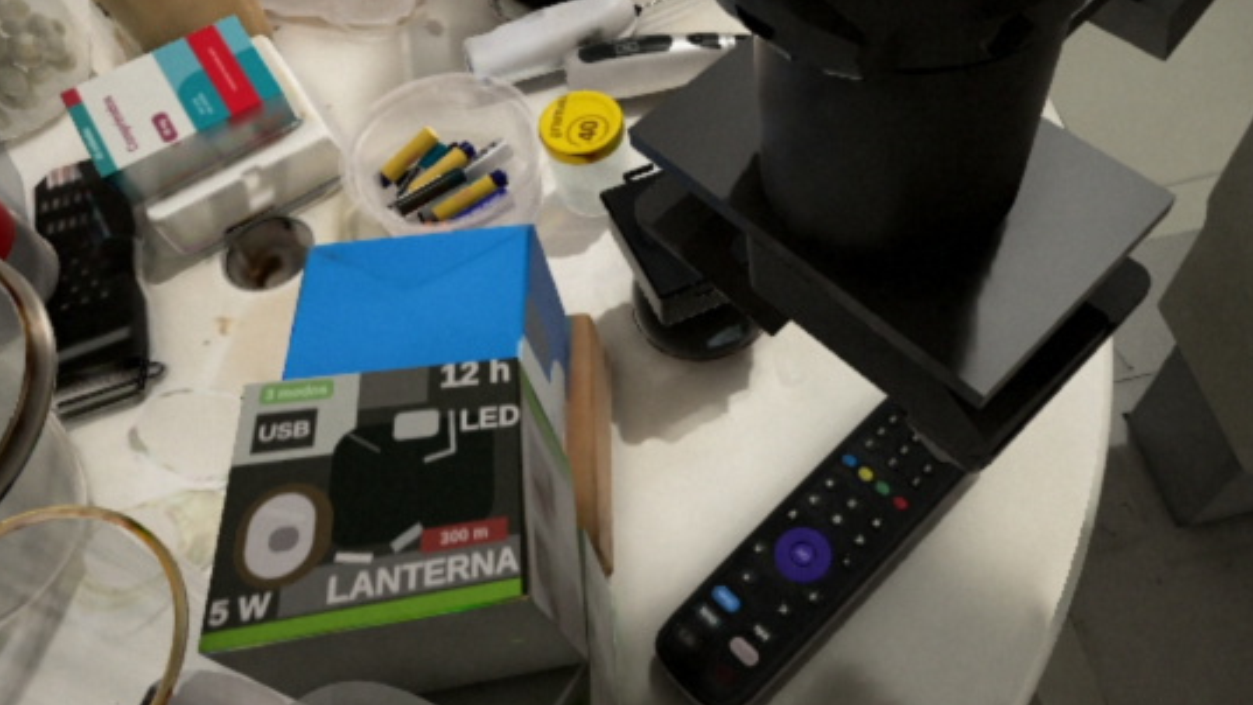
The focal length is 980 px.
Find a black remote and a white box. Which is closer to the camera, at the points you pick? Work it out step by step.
Black remote: pixel (799, 603), depth ≈ 39.7 cm
White box: pixel (204, 213), depth ≈ 51.1 cm
Comparison: 39.7 < 51.1
Closer: black remote
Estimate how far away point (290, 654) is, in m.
0.273
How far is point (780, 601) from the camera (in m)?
0.397
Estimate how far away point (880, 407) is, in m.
0.438
